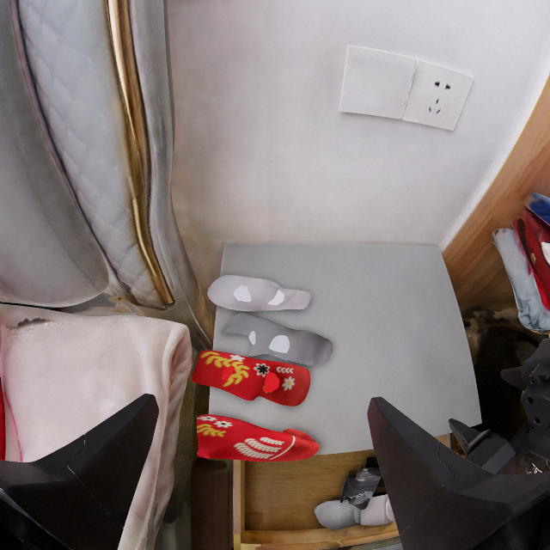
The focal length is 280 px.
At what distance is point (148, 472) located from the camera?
22.4 centimetres

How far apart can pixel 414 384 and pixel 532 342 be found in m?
0.565

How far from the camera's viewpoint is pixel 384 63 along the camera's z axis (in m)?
0.222

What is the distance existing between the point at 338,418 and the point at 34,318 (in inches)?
16.26

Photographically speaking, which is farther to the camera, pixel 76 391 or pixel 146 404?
pixel 76 391

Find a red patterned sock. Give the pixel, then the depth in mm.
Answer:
(224,436), 321 mm

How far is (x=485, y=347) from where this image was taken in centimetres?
59.7

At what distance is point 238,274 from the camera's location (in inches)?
18.08

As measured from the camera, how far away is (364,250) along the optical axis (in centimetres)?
48.7

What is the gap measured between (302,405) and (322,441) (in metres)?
0.059

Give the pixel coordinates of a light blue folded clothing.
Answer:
[528, 311]

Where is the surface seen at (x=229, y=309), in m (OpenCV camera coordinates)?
(-0.070, 0.054, 0.426)

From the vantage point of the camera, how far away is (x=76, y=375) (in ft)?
0.732

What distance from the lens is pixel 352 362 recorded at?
1.252 ft

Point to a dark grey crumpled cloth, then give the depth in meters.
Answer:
(359,493), 0.335 meters

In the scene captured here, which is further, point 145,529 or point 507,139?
point 507,139

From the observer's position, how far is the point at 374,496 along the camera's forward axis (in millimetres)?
356

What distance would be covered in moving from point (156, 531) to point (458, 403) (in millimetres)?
485

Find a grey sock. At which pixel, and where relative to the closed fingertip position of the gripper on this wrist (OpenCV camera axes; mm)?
(299, 349), offset (41, 53, 288)

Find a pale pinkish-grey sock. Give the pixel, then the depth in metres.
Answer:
(259, 297), 0.429 metres

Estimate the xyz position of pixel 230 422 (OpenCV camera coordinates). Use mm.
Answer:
(-59, 197, 331)

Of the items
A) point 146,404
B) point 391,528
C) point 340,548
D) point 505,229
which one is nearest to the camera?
point 146,404
